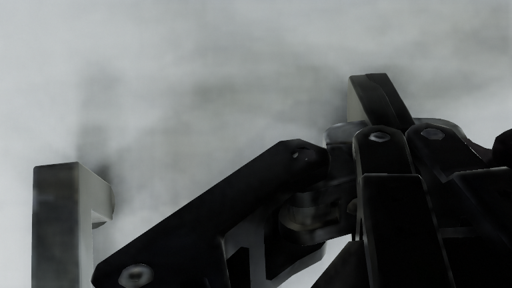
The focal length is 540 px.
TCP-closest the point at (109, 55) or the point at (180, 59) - The point at (180, 59)
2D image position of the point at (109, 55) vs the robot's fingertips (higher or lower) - Higher
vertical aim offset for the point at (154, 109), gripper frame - 0.5 cm down
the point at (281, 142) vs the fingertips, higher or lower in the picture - Lower
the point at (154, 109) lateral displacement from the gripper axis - 6.7 cm to the left
